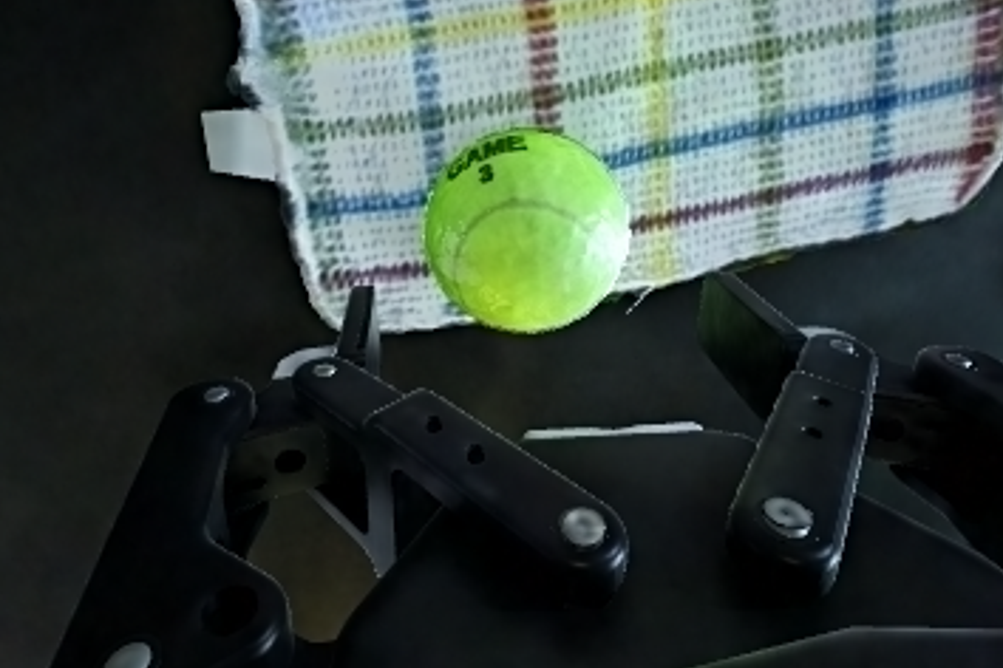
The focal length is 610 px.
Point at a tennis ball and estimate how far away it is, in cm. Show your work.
Pixel: (517, 205)
Opposite edges: (422, 230), (629, 230)
Apparent size = 629 - 422 = 207 px
Real size ~ 6.4 cm
Distance = focal length * real size / apparent size = 610 * 6.4 / 207 = 18.9 cm
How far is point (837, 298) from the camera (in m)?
0.269
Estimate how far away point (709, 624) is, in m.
0.068
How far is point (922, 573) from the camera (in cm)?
7.3
